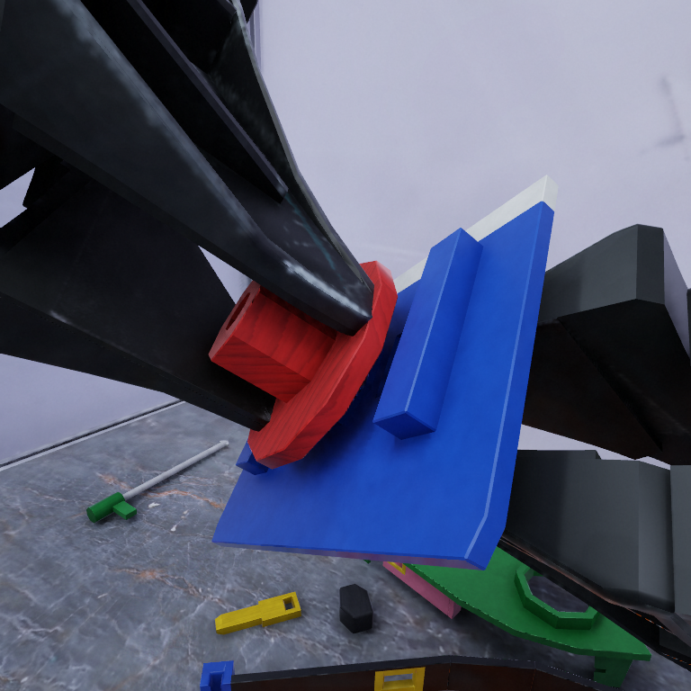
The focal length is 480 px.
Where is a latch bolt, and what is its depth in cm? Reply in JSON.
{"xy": [253, 616], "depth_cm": 37.4}
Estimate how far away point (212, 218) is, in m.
0.085
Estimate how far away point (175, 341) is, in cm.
11.7
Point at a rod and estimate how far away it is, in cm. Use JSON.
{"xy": [99, 509], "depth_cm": 47.5}
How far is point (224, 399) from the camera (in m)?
0.116
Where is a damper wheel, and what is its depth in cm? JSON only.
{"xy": [309, 371], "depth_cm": 10.9}
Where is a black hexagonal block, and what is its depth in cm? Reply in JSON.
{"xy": [349, 609], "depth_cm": 36.8}
